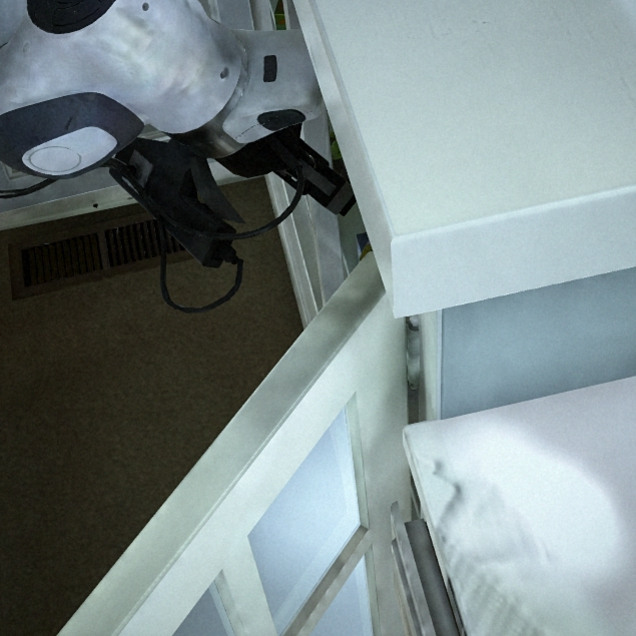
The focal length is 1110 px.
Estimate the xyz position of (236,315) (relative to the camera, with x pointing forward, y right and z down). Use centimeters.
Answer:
(184.8, -13.6, -0.3)

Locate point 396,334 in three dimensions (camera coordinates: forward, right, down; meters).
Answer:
(0.676, 0.048, 0.010)

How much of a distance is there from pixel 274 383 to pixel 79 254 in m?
1.42

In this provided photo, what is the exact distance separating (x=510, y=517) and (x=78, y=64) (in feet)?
1.27

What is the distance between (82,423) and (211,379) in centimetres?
21.4

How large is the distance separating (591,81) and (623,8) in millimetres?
61

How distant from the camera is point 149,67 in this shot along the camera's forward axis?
0.71 meters

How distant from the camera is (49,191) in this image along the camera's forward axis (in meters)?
1.89

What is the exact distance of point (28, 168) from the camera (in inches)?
30.29

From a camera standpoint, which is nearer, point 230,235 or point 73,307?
point 230,235

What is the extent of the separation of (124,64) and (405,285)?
0.898 feet

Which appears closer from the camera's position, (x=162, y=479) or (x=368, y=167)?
(x=368, y=167)

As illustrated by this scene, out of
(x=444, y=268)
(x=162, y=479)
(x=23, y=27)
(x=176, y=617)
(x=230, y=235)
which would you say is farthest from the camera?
(x=162, y=479)

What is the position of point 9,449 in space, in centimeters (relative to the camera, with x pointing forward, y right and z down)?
(172.8, -48.2, 20.5)

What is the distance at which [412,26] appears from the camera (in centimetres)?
59.8

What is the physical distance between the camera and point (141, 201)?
0.85 m

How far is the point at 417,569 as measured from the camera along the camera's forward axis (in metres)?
0.75

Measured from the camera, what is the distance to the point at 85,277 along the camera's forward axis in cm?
192.1

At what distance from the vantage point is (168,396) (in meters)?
1.76

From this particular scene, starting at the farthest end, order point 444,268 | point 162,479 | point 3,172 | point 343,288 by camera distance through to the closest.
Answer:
point 3,172, point 162,479, point 343,288, point 444,268

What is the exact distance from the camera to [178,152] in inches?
32.98

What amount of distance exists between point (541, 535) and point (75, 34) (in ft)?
1.35

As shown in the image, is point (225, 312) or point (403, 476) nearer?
point (403, 476)
